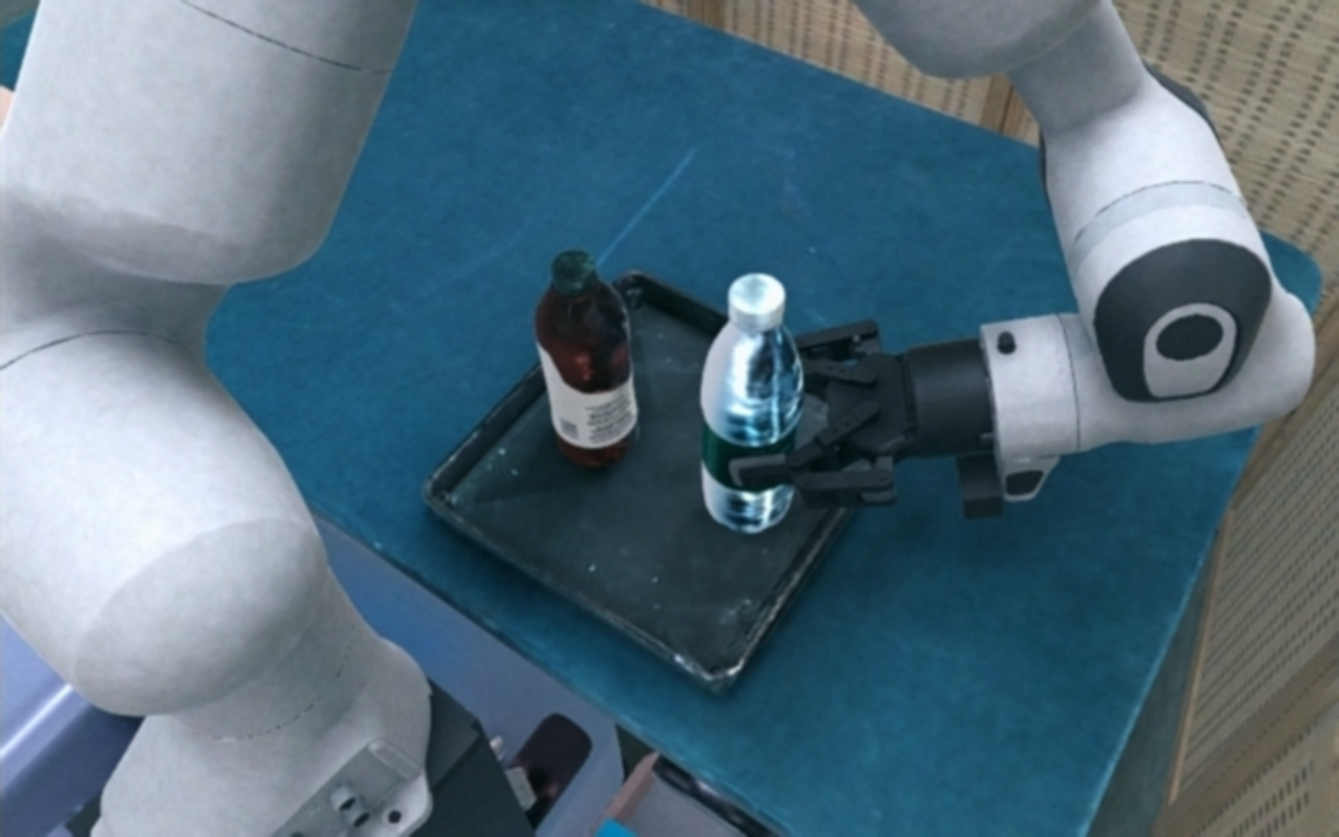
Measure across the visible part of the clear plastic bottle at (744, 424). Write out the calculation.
Real size ≈ 6.2 cm
Edges: (703, 424), (798, 424)
Apparent size = 798 − 703 = 95 px
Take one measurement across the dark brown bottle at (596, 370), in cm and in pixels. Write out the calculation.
Real size ≈ 6.2 cm
Edges: (545, 378), (630, 365)
Apparent size = √((630 − 545)² + (378 − 365)²) = 86 px
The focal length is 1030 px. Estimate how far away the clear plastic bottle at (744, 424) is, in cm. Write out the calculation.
Distance = focal length × real size ÷ apparent size = 1030 × 6.2 ÷ 95 = 67.2 cm
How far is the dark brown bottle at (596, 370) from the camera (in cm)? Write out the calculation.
Distance = focal length × real size ÷ apparent size = 1030 × 6.2 ÷ 86 = 74.3 cm
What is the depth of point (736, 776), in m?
0.673
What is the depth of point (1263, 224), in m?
1.264
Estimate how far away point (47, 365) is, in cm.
37.9
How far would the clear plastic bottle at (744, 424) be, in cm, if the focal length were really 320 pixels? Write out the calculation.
Distance = focal length × real size ÷ apparent size = 320 × 6.2 ÷ 95 = 20.9 cm
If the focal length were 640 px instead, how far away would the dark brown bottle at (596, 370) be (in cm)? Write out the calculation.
Distance = focal length × real size ÷ apparent size = 640 × 6.2 ÷ 86 = 46.1 cm
